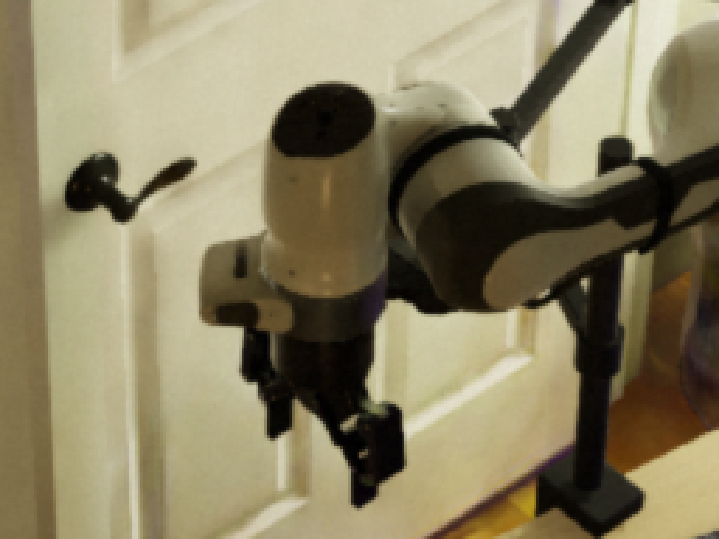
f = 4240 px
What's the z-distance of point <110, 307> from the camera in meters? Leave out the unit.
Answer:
4.29
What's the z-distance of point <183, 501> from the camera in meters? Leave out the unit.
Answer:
4.59
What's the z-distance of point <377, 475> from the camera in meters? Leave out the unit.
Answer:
3.03
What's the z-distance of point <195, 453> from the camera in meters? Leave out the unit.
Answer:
4.55
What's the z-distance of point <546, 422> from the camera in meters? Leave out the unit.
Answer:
5.04
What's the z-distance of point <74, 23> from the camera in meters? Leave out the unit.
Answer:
3.99
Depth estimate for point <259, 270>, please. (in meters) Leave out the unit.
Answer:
2.97
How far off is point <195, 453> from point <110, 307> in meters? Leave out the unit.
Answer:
0.32
